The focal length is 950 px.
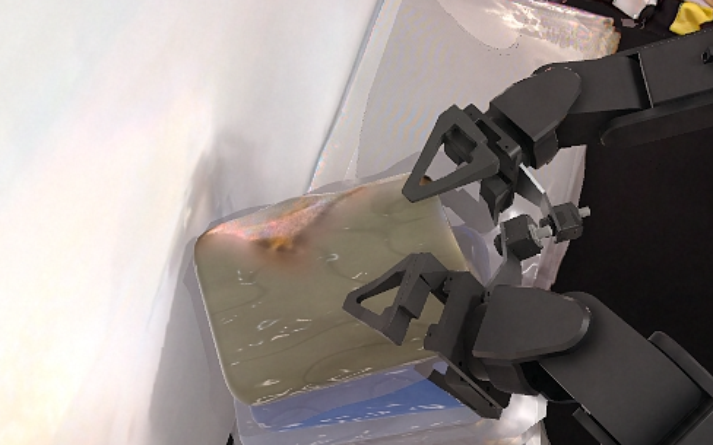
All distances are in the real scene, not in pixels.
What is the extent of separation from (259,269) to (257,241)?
0.083ft

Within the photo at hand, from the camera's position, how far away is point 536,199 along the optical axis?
83.6 cm

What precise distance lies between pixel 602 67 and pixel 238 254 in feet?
1.20

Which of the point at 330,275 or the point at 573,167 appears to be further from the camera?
the point at 573,167

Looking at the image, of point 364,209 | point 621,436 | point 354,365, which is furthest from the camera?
point 364,209

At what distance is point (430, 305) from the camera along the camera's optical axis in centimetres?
77.5

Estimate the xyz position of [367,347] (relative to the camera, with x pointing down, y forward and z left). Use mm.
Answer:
(100, 761, -9)

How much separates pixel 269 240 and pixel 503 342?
25.0 cm

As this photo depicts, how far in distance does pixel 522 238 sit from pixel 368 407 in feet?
0.64

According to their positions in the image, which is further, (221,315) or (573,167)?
(573,167)

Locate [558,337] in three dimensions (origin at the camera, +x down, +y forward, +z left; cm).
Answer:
(7.5, 61.5, -13.1)

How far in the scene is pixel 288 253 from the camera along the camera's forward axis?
2.632 feet

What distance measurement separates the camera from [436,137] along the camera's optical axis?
0.80m

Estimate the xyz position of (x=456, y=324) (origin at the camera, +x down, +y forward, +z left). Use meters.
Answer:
(0.072, 0.672, -0.071)

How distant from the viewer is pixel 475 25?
1.29m

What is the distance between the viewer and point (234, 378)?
0.76m

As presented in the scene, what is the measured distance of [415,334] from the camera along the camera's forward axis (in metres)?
0.76

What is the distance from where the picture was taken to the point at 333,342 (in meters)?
0.76

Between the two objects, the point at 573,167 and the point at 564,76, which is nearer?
the point at 564,76

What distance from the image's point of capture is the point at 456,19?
4.242ft

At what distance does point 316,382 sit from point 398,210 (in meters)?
0.16

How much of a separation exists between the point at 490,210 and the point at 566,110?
4.42 inches

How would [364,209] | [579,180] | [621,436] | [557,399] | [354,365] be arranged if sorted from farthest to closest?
1. [579,180]
2. [364,209]
3. [354,365]
4. [557,399]
5. [621,436]
